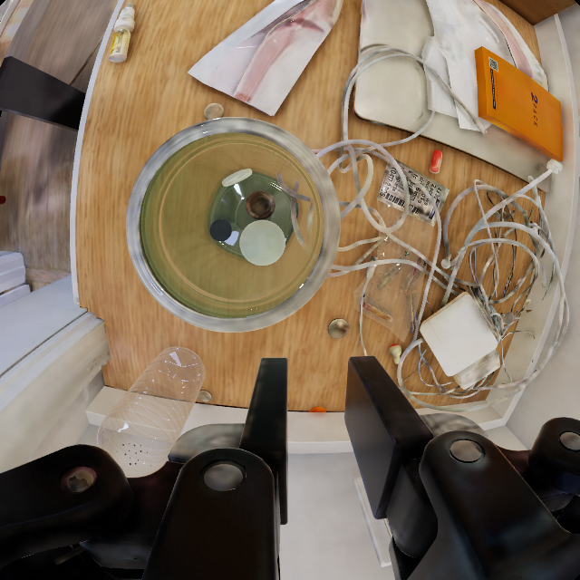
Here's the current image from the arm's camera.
**Question:** The tangled white cables at (553, 166) — depth?
**Answer:** 21.0 centimeters

**Question:** Find the distance between the orange rectangular case at (518, 107) and the camera.
**Answer:** 20.1 centimeters

**Question:** Depth of the white pink cloth at (263, 43) from the viewer?
**Answer:** 19.4 centimeters

**Question:** What's the camera's distance to the small clear bag at (381, 282)?
**Answer:** 27.8 centimeters

**Question:** Would you say the white square adapter at (463, 323) sits under 60 centimeters away from the camera?
**Answer:** yes

**Question:** Where along the depth axis is the dark brown disc at (265, 207), counting from the camera?
**Answer:** 24.6 centimeters

**Question:** Is the gap between the camera and pixel (329, 331) smaller than 60 centimeters?
**Answer:** yes

